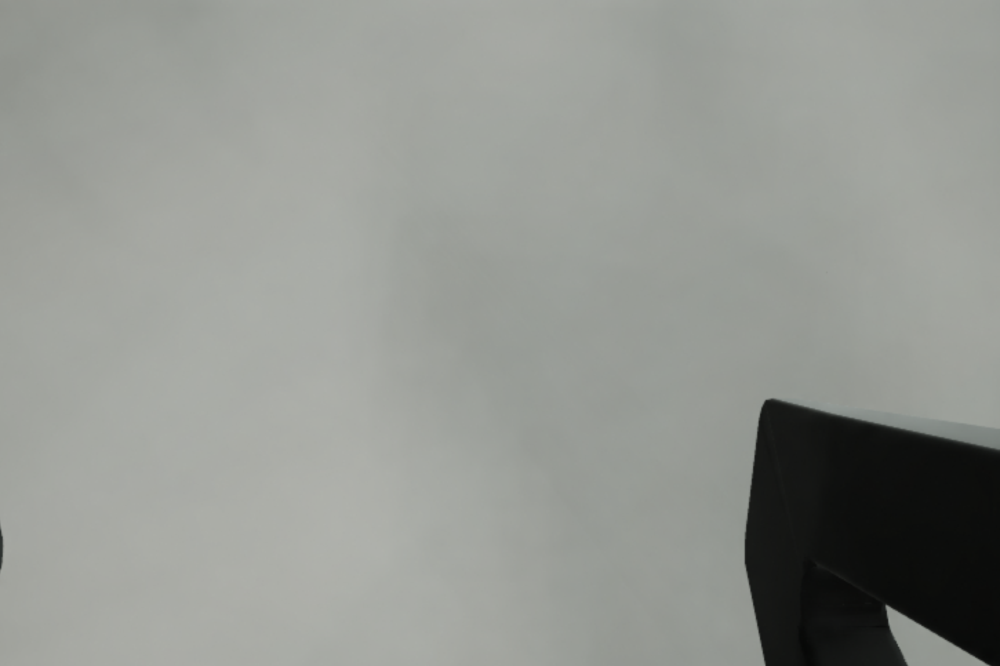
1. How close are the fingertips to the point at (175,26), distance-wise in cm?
27.6cm.
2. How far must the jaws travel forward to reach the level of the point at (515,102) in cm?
24.0cm.
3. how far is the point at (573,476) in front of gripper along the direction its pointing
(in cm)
16.3cm.
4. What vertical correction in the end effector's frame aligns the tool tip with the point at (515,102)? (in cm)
Down: 1.6cm.
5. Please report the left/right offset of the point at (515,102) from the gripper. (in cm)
Right: 2.0cm.
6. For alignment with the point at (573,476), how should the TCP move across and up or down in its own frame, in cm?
Right: 3.2cm and down: 9.0cm.
